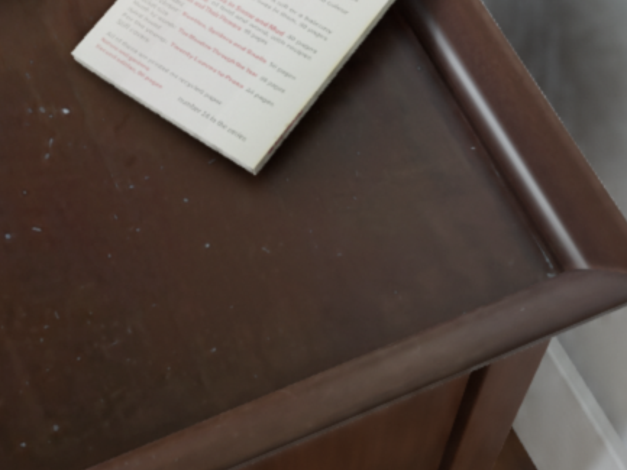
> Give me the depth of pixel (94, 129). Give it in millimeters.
687 millimeters.
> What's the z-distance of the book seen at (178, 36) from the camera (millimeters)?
699 millimeters.
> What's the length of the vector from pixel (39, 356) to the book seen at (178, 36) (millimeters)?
187 millimeters.
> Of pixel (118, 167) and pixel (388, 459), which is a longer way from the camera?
Pixel (388, 459).
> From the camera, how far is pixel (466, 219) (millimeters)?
669 millimeters.
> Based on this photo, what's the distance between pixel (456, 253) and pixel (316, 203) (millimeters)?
73 millimeters.
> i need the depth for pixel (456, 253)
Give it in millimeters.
660 millimeters.
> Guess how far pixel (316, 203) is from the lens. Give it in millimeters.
671 millimeters.
